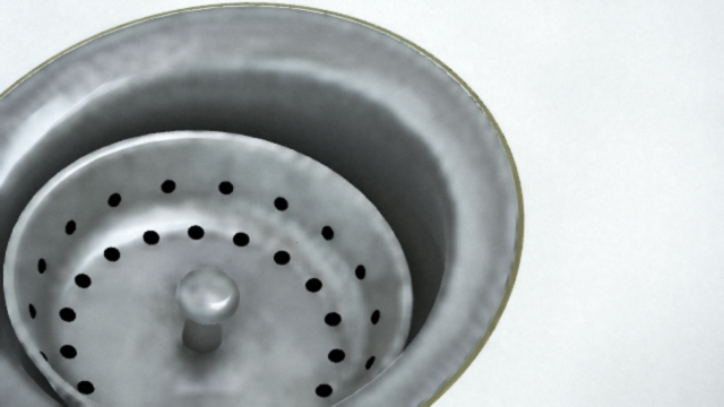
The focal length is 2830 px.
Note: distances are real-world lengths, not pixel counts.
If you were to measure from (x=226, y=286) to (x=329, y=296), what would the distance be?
0.03 meters

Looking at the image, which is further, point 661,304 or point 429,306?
point 429,306

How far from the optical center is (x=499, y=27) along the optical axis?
1.836 ft

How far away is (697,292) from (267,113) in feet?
0.35

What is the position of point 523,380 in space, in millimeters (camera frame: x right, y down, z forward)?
(29, 32, 507)

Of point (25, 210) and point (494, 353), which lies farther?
point (25, 210)

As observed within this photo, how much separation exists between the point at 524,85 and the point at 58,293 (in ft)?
0.33

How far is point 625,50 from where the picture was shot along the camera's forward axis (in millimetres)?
551

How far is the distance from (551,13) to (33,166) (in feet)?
0.35

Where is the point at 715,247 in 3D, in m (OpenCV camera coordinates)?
(0.065, 0.008, 0.518)

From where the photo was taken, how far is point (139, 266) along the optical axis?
0.57m

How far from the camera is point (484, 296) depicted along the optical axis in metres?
0.52

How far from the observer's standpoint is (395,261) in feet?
1.82

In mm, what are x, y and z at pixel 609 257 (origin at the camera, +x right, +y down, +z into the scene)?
(45, 10, 521)

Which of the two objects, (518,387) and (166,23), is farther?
(166,23)

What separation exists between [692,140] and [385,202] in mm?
72

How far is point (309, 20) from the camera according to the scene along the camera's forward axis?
1.859ft

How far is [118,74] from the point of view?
1.857 ft

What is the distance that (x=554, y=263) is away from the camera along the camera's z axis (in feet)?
1.72

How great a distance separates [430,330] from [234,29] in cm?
8.5

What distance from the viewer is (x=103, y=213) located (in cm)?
57.0
